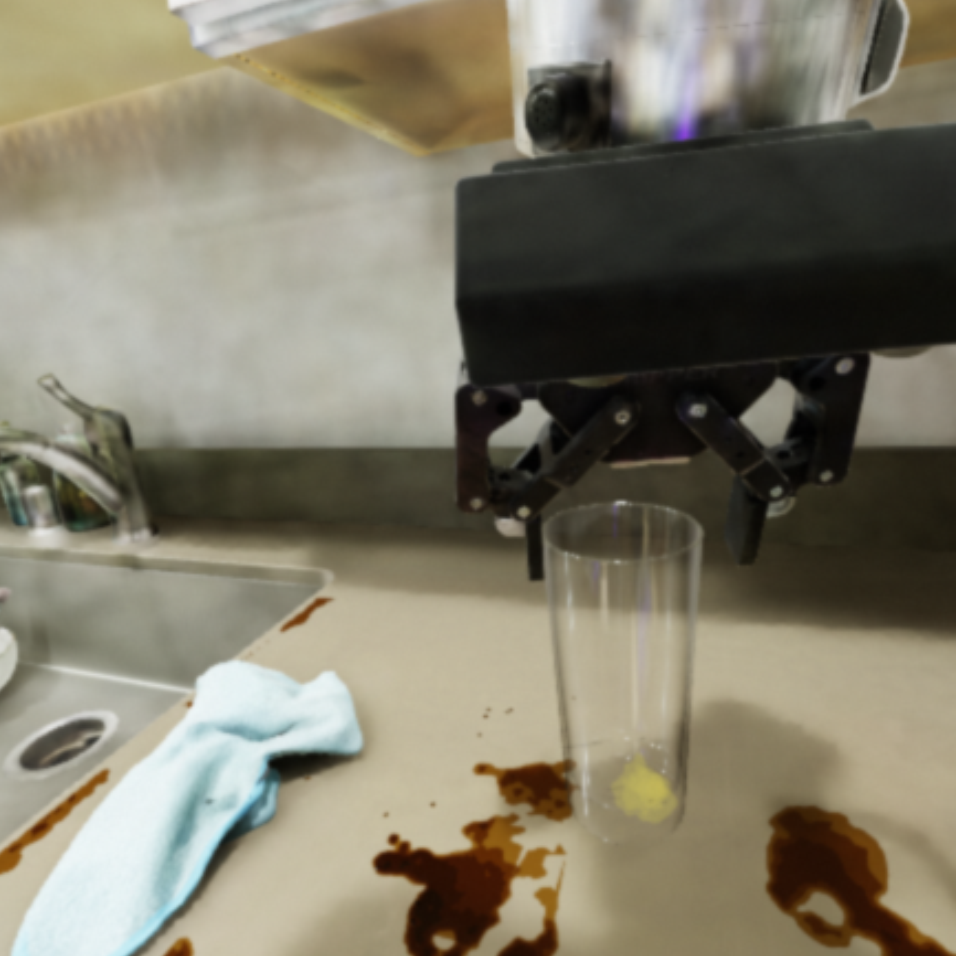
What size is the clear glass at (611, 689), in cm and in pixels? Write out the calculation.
Actual size ≈ 17.1 cm
Edges: (601, 838), (624, 501)
Size in pixels = √((624 − 601)² + (838 − 501)²) = 338 px
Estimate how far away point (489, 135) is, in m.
0.590
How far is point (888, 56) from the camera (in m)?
0.175
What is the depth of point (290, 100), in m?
0.667
